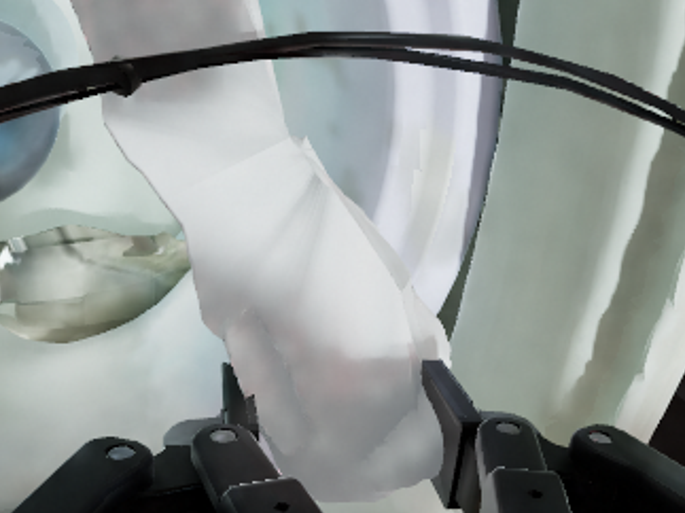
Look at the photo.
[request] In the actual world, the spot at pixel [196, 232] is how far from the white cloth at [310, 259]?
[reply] 2.6 centimeters
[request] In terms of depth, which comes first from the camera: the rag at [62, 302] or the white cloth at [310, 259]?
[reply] the white cloth
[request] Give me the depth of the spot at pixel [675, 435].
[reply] 61.5 centimeters
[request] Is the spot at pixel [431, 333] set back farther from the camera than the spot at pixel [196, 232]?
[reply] yes
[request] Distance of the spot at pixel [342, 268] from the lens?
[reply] 15.2 centimeters
